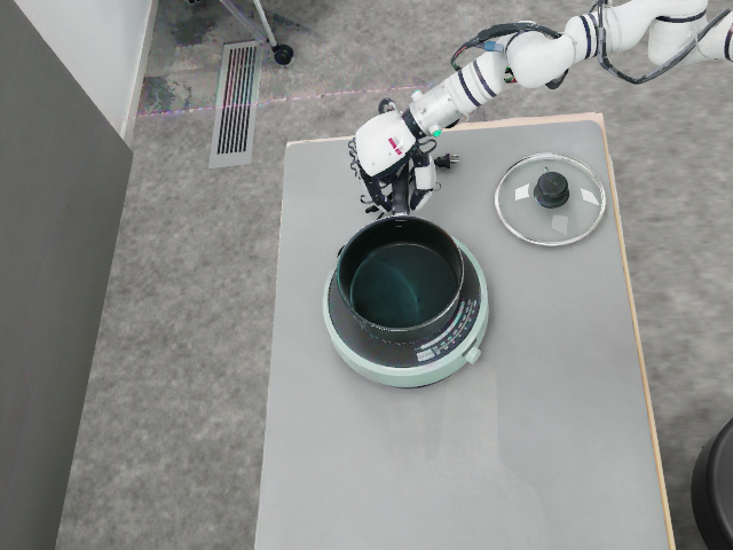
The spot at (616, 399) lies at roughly 1.11 metres from the camera.
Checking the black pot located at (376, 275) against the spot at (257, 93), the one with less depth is the black pot located at (376, 275).
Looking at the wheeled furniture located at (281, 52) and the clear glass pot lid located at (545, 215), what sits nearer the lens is the clear glass pot lid.
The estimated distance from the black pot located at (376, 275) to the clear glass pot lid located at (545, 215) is 0.32 metres.
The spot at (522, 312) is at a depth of 1.20 metres.
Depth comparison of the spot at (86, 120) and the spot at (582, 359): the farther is the spot at (86, 120).
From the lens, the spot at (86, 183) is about 2.16 metres away.
